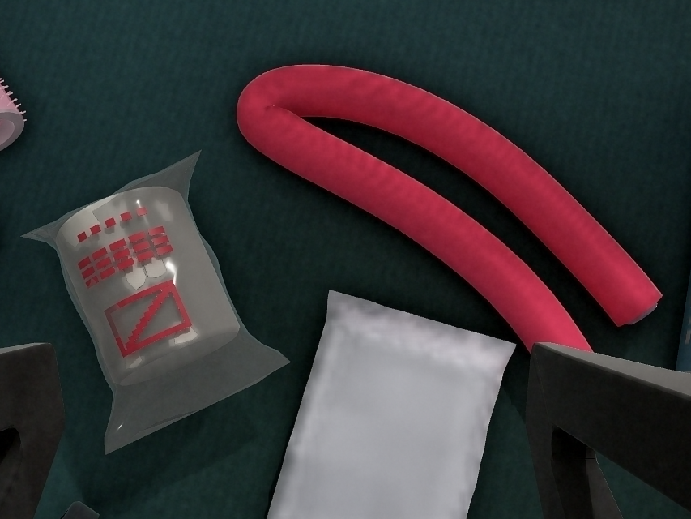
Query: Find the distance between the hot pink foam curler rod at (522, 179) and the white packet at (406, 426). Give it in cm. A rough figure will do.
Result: Straight line: 7 cm.
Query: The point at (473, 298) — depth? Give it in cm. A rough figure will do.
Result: Estimated at 22 cm.
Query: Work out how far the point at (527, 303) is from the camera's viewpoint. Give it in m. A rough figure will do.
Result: 0.20 m.
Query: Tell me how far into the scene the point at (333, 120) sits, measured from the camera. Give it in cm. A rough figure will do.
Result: It's about 23 cm away.
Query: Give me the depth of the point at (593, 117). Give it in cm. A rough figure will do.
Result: Roughly 23 cm.
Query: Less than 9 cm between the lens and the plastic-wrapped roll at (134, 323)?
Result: No
